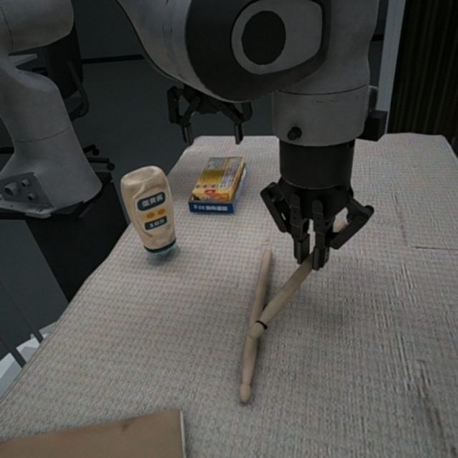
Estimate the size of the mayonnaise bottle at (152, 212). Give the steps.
Physical size ≈ 12.2 cm
Edge pixels: (138, 168), (163, 246)
Size in the image = √((163 - 138)² + (246 - 168)²) = 82 px
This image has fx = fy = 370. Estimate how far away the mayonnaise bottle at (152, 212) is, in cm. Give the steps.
Distance = focal length × physical size / size in the image = 370 × 12.2 / 82 = 55.0 cm
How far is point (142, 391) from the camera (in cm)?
41.2
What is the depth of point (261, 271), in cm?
52.4
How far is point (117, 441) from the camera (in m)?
0.357
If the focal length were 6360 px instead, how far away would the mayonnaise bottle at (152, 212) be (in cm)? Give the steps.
Distance = focal length × physical size / size in the image = 6360 × 12.2 / 82 = 946.2 cm
